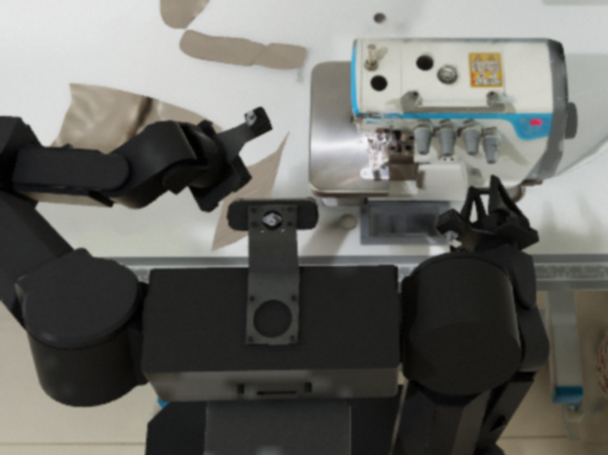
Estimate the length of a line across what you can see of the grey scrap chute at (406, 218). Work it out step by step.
Real size ≈ 7.0 cm
Opposite edges: (406, 200), (406, 244)
Apparent size = 244 - 200 = 44 px
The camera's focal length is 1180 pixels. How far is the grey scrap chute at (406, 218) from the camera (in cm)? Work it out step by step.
Depth = focal length × real size / apparent size = 1180 × 7.0 / 44 = 187.7 cm
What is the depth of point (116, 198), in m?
1.367
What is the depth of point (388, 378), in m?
1.223
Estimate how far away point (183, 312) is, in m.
1.208
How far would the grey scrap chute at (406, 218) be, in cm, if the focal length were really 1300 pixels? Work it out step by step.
Depth = focal length × real size / apparent size = 1300 × 7.0 / 44 = 206.8 cm
